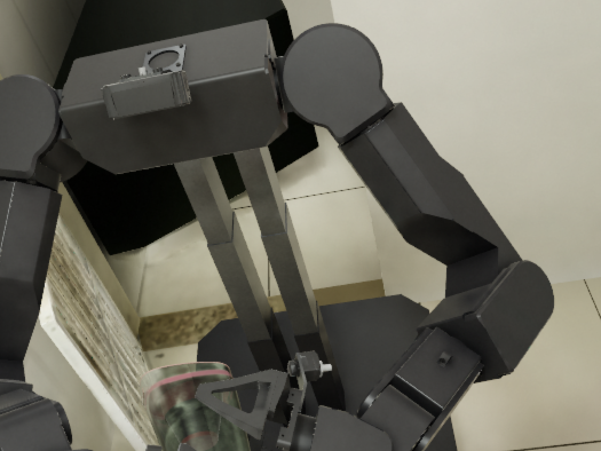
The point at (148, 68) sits 0.86 metres from the camera.
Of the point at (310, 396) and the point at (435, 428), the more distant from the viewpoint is the point at (310, 396).
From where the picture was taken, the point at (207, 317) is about 2.27 metres away.
